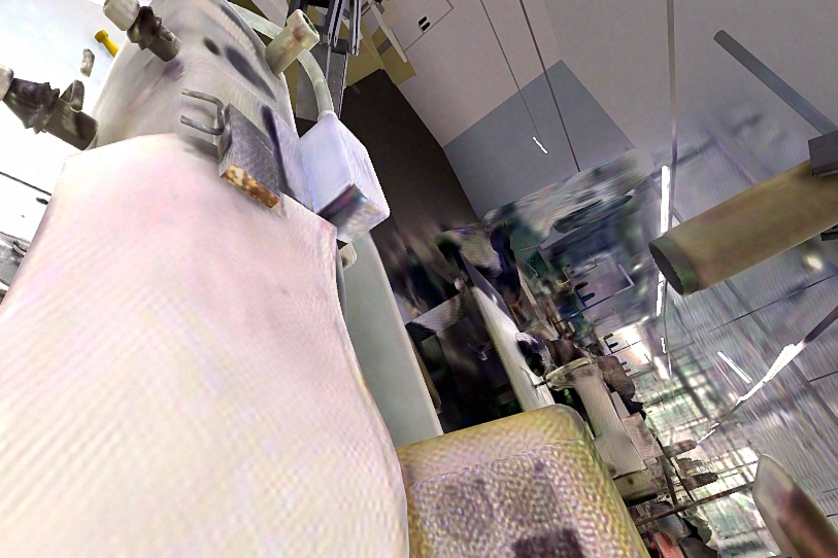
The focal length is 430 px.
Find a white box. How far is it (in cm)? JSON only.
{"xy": [348, 170], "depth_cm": 18.6}
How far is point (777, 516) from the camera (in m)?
0.23
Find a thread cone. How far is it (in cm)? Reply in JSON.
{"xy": [712, 256], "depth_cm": 22.4}
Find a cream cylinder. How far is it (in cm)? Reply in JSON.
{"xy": [297, 27], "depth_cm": 22.0}
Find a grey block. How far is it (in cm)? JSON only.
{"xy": [255, 178], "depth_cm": 14.9}
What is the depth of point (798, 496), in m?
0.22
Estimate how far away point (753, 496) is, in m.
0.27
